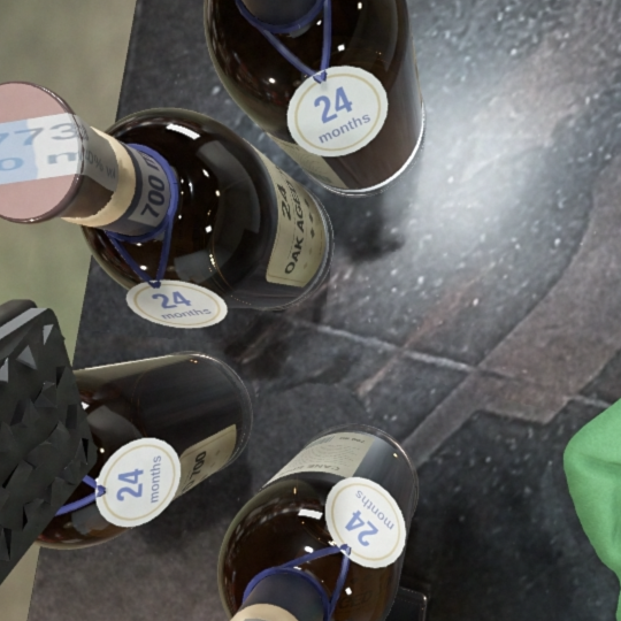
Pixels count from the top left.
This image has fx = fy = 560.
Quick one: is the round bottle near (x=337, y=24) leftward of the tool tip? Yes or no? yes
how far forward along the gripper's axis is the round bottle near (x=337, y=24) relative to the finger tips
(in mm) 199 millimetres
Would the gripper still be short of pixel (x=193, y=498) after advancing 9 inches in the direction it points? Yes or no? yes
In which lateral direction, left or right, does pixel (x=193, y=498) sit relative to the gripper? left
